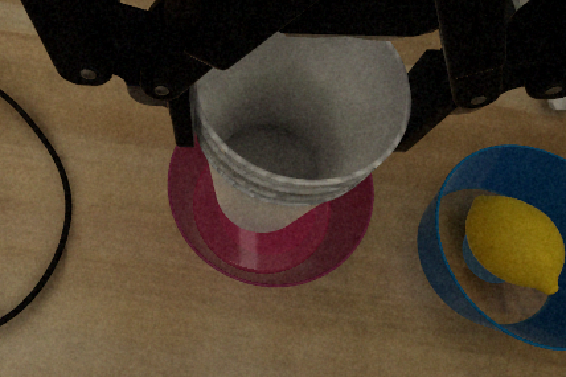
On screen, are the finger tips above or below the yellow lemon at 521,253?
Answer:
In the 2D image, the finger tips are above the yellow lemon at 521,253.
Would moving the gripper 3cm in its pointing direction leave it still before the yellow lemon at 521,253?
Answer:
yes
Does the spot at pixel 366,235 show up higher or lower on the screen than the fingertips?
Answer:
In the photo, the spot at pixel 366,235 appears lower than the fingertips.
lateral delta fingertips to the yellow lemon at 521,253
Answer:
It's 0.146m right.
